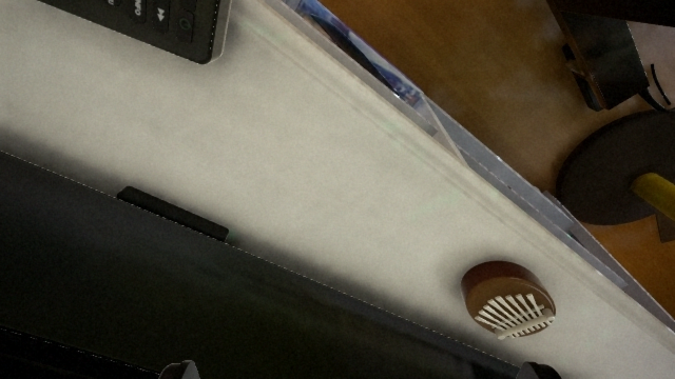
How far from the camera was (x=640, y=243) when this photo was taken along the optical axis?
972mm

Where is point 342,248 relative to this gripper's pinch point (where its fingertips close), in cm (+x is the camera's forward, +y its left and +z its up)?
(10.3, 0.2, 0.8)

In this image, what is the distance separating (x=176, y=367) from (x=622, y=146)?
3.337ft

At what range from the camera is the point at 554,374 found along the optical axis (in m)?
0.073

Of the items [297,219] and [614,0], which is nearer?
[297,219]

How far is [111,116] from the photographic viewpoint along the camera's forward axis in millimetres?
154

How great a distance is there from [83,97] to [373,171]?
15.2 centimetres

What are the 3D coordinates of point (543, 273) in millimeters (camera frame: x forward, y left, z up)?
(197, -137, -56)

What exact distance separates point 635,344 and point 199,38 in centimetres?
36.0

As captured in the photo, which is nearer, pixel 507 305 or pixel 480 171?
pixel 507 305

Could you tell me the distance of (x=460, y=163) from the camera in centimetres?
16.6

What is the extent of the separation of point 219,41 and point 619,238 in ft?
4.282

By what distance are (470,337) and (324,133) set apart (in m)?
0.210

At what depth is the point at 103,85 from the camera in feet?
0.476

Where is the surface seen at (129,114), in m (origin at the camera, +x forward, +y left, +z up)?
(0.152, 0.107, 0.039)

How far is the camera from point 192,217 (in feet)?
0.592

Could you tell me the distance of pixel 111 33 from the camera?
132mm

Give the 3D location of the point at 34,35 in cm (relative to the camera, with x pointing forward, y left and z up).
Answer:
(13.4, 13.7, 7.0)

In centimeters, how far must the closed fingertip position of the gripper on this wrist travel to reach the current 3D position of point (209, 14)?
12.0

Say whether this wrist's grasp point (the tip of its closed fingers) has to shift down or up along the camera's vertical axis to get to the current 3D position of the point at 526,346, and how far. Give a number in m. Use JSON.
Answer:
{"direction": "down", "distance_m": 0.083}

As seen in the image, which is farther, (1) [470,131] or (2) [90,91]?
(1) [470,131]

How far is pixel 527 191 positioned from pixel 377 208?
697 mm

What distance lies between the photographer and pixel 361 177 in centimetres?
16.5

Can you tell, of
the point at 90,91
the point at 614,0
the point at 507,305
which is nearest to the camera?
the point at 90,91

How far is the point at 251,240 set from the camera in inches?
7.73

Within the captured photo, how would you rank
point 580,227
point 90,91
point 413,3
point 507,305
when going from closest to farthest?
point 90,91
point 507,305
point 413,3
point 580,227

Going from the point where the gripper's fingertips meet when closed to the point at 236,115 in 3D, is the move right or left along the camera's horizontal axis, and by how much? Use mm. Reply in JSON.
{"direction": "left", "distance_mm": 56}
